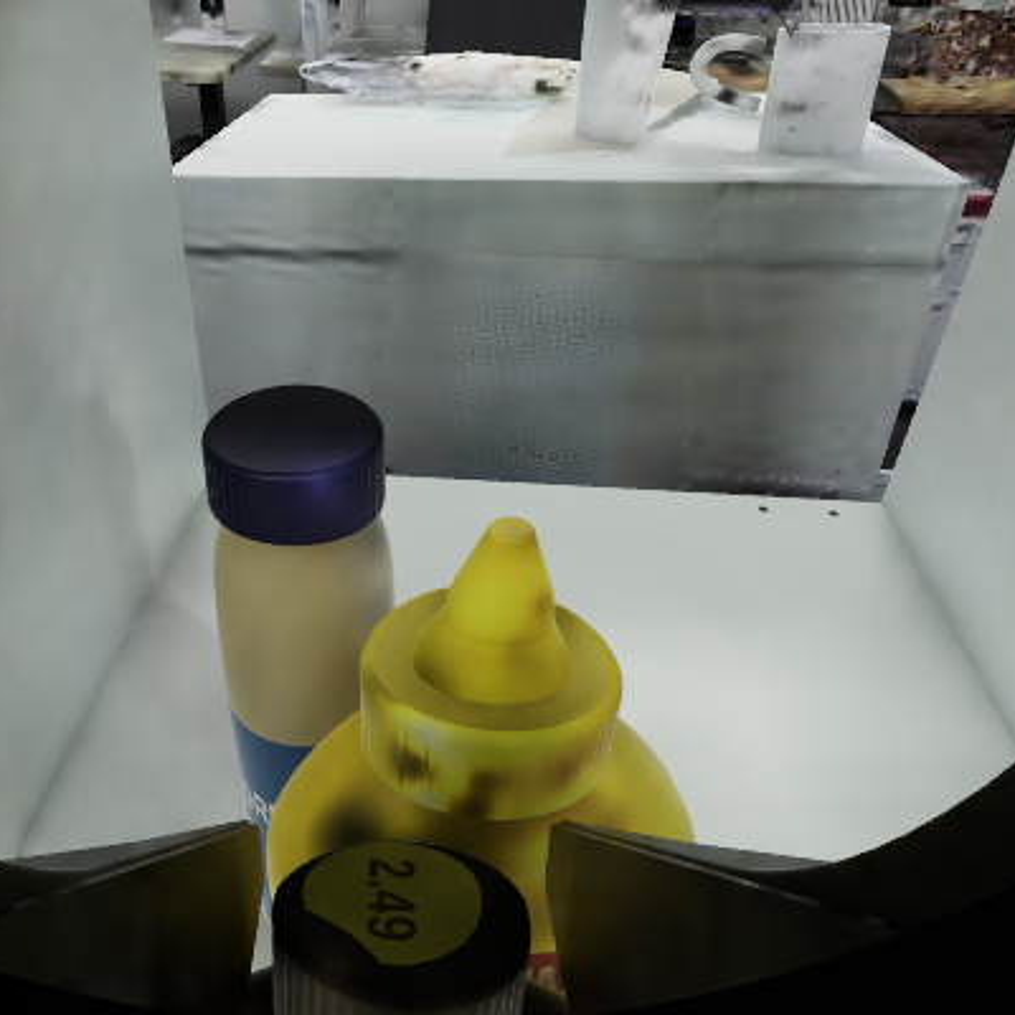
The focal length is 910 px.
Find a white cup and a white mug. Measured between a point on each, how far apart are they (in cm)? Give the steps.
White cup: pixel (617, 105), depth ≈ 63.3 cm
White mug: pixel (823, 69), depth ≈ 57.5 cm
Offset across the image ≈ 11.5 cm
Depth offset = 63.3 − 57.5 = 5.8 cm
Total distance = √(offset across the image² + depth offset²) = √(11.5² + 5.8²) = 12.9 cm
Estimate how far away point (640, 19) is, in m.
0.603
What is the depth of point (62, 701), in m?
0.316
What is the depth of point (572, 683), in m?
0.136
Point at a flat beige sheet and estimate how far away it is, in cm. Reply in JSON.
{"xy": [562, 138], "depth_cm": 65.6}
